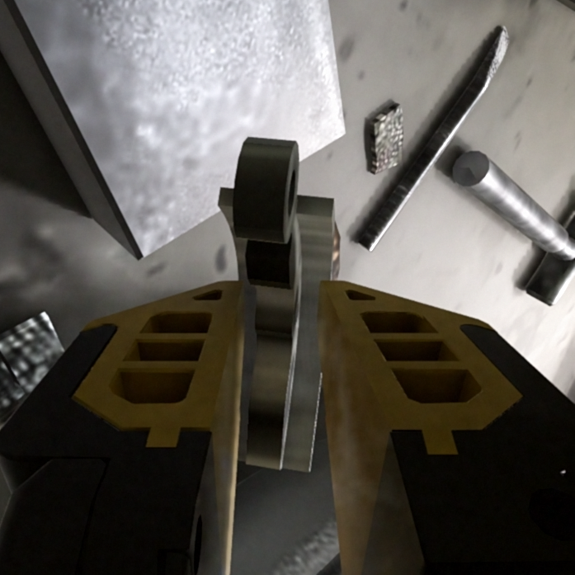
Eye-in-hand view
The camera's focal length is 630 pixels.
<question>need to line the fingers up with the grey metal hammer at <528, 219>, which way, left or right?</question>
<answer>Right.</answer>
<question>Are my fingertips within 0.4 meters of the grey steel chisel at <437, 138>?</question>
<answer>Yes.</answer>
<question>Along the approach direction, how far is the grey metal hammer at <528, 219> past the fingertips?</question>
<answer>0.228 meters.</answer>
